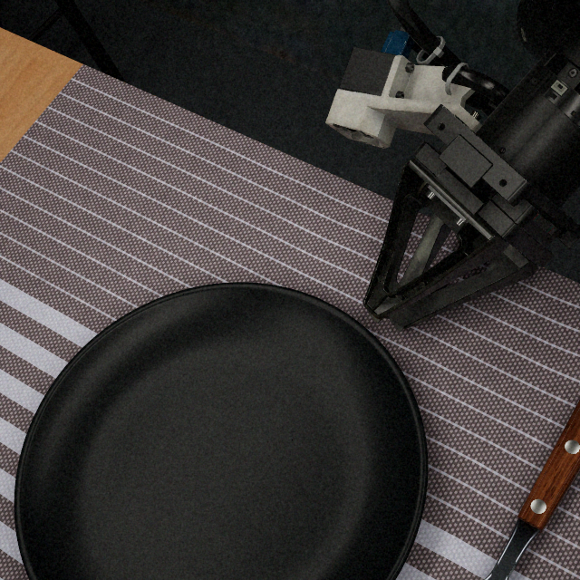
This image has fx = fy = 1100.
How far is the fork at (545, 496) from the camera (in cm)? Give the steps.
Physical span ≈ 1.4 cm
Edges: (531, 489), (559, 504)
Span in the image = sqrt((559 - 531)^2 + (504 - 489)^2) = 32 px
Depth = focal length * physical span / span in the image = 1100 * 1.4 / 32 = 48.1 cm
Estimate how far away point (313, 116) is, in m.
1.49
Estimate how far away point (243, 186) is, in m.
0.65
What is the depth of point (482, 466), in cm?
54.7
